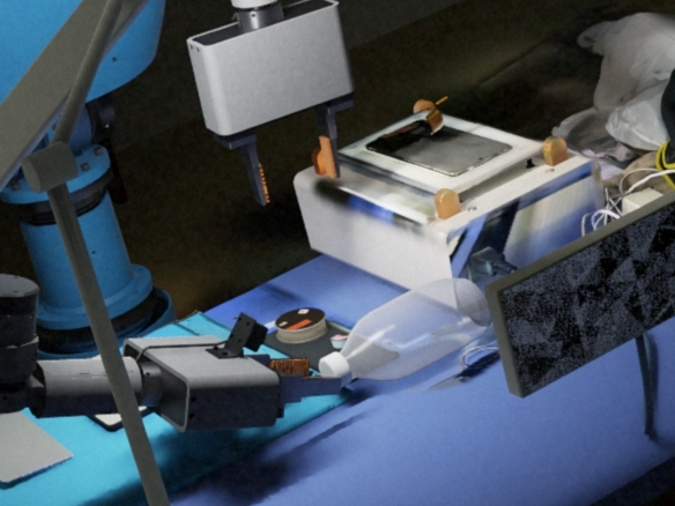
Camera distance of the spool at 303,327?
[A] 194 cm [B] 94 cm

[A]

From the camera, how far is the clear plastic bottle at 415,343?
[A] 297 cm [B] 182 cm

[B]

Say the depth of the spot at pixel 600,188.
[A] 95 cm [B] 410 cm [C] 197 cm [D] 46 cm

[C]

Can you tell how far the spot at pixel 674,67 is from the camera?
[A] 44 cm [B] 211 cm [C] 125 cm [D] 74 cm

[B]

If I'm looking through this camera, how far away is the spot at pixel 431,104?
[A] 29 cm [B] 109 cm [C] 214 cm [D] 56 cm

[C]

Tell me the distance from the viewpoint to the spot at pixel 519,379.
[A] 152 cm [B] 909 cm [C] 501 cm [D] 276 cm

[A]

